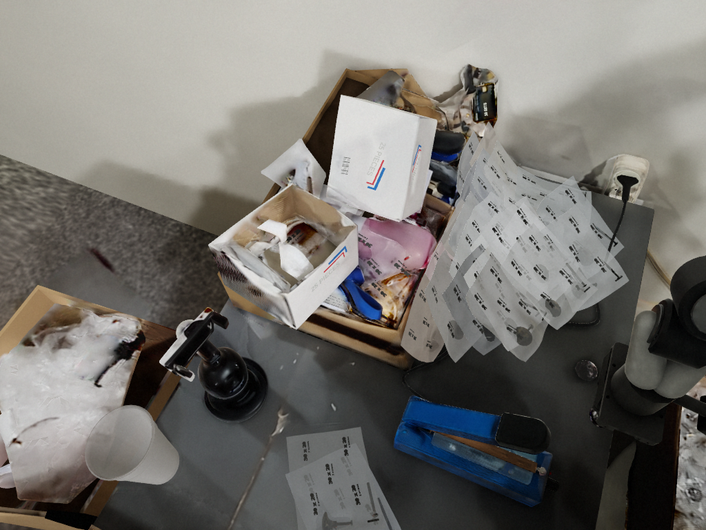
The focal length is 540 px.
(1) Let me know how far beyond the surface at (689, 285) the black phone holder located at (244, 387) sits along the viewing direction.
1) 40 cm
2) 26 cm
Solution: 2
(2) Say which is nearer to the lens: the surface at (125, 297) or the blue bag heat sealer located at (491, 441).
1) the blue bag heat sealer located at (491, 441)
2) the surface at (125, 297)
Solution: 1
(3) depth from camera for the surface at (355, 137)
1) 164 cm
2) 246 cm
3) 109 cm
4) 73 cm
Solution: 4
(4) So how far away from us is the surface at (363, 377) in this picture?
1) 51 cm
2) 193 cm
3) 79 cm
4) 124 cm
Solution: 3
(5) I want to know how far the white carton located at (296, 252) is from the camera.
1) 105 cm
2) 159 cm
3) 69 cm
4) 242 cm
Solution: 3
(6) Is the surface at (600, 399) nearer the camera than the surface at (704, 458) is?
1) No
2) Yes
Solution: 2
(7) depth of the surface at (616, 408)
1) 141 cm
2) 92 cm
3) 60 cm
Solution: 3
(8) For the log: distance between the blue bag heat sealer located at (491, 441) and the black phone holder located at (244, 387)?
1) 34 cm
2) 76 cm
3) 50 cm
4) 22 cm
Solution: 1
